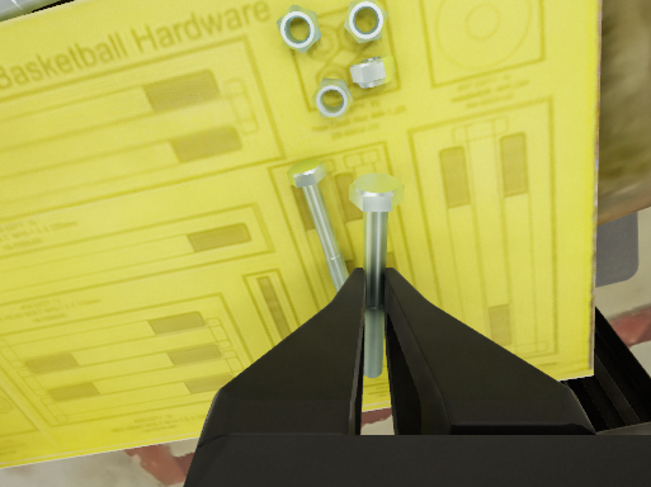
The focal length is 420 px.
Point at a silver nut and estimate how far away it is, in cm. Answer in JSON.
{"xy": [376, 71], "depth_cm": 13.8}
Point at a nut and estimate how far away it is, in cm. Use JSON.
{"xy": [338, 113], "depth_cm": 14.9}
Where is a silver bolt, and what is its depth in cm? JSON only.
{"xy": [315, 170], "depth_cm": 15.5}
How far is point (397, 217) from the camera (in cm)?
17.7
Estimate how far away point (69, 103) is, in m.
0.156
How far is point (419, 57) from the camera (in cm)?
14.8
